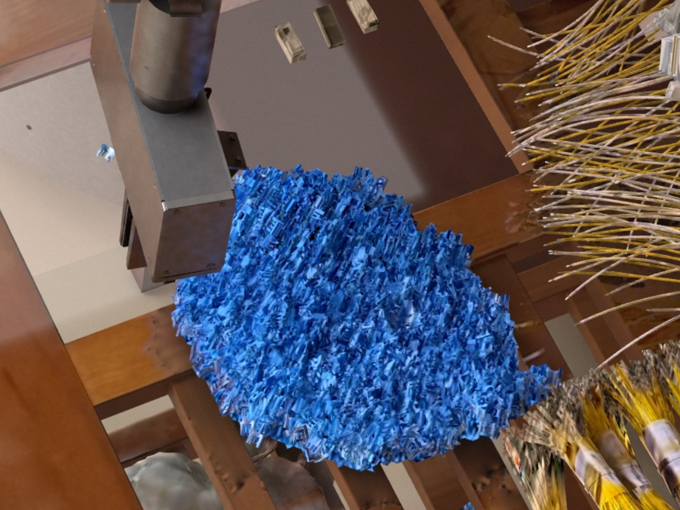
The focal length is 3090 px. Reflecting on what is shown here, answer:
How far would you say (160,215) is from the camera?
178.5 cm

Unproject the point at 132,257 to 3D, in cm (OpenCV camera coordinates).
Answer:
(-13.1, 0.2, 195.2)

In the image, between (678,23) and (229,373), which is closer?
(229,373)

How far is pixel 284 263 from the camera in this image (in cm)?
200.2

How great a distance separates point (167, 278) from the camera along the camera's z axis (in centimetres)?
184.0

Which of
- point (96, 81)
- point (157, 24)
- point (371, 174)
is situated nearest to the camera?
point (157, 24)

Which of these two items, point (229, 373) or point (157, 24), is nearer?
point (157, 24)

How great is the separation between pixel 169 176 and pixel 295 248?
9.58 inches

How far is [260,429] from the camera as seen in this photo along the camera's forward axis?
194.5 centimetres

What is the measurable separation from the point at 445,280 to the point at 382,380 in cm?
8.7

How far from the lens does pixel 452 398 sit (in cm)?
197.0

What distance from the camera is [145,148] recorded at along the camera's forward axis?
179.5cm

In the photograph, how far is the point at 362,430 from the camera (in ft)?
6.40

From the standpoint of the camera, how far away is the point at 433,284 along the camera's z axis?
2.01m

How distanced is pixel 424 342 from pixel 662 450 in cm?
17.0

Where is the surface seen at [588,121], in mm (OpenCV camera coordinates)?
(167, -90, 2076)

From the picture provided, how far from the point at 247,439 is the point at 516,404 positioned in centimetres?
17.4
